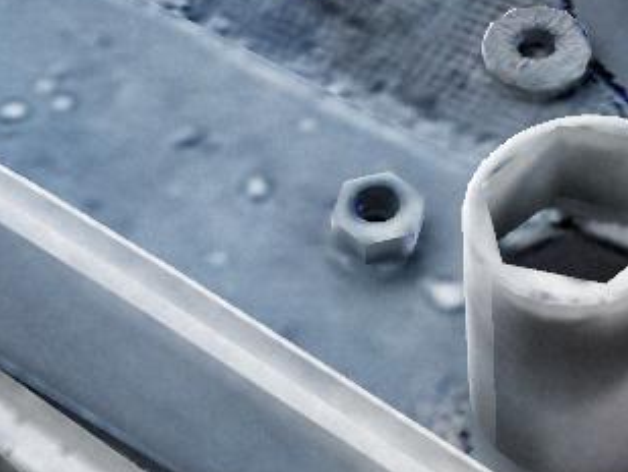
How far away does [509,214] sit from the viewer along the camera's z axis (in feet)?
1.128

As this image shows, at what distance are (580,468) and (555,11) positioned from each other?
0.107m

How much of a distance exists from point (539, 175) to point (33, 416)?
0.096 m

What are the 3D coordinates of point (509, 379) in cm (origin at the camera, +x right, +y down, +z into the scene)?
(3.1, 2.2, 34.2)

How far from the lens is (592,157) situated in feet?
1.117

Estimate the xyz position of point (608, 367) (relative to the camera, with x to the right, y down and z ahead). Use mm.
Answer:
(45, 20, 331)

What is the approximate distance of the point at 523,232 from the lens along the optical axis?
34.7 cm

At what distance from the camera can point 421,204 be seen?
38.8 cm

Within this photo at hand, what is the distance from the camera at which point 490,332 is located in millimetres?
336

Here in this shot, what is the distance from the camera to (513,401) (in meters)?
0.346

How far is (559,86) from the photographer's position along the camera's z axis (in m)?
0.414

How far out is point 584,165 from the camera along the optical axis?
0.343m

